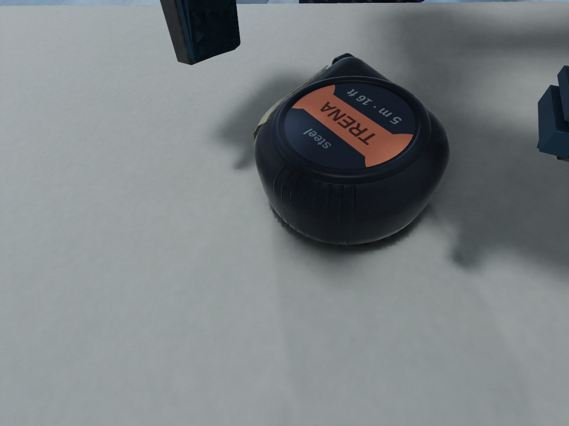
Operator: Would the spot at pixel 514,167 be more than 8.3 centimetres from the camera in this shot?
Robot: Yes.
Operator: Let me know the depth of the spot at pixel 457,194.
Robot: 10 centimetres.
Operator: Guess how far the spot at pixel 1,48 is from the lens.
Robot: 25 centimetres.
Operator: So how far is the spot at pixel 121,158 from the spot at pixel 40,19?
Robot: 28 centimetres.
Operator: Figure out whether the spot at pixel 40,19 or the spot at pixel 121,158 is nearer the camera.
Robot: The spot at pixel 121,158.
